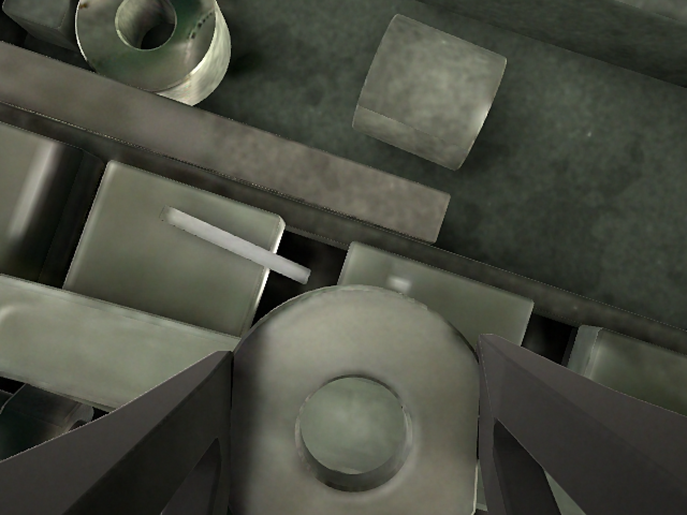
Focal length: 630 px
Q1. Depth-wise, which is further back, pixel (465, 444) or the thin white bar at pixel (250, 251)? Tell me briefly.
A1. The thin white bar at pixel (250, 251).

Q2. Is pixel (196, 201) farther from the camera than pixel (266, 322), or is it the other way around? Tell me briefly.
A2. The more distant is pixel (196, 201).

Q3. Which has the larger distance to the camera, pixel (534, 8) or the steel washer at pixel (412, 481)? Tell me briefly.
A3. It would be pixel (534, 8).

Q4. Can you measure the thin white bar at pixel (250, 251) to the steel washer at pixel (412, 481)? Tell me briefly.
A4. Roughly 2.6 in in a straight line.

